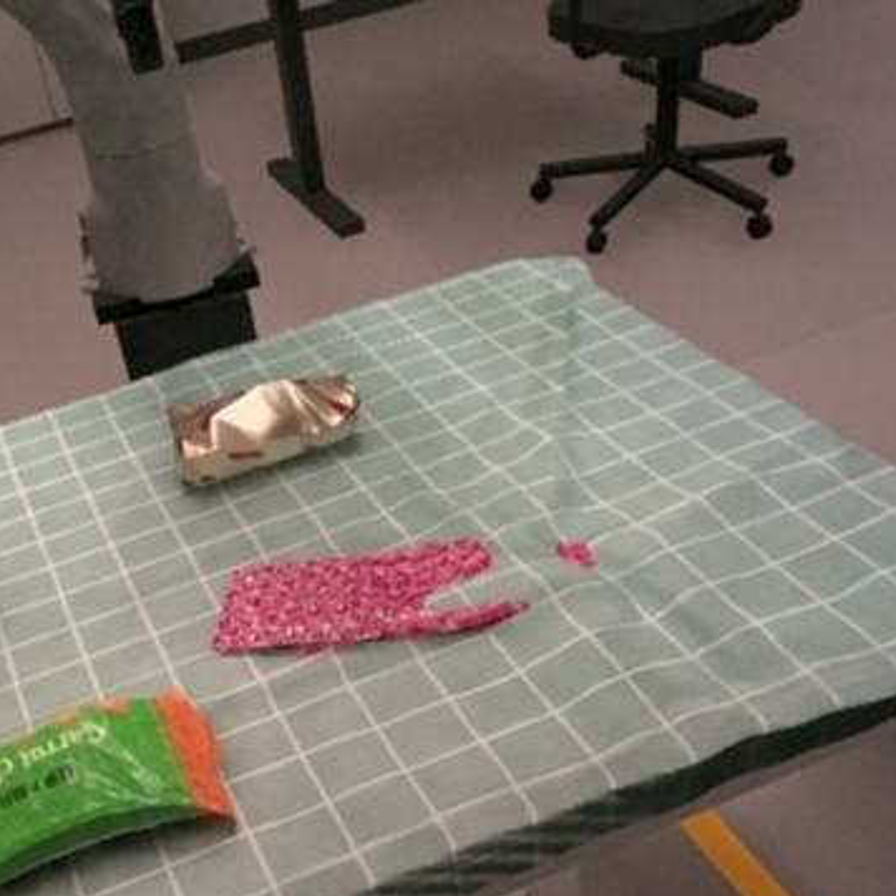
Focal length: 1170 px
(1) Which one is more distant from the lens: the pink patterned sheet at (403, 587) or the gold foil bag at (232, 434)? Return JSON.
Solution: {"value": "gold foil bag"}
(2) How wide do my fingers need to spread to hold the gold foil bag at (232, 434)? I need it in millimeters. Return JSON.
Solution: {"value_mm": 61}
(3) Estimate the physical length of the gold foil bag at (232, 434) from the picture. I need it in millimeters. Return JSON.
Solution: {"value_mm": 150}
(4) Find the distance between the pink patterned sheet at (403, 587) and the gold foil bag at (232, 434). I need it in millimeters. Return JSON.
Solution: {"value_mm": 209}
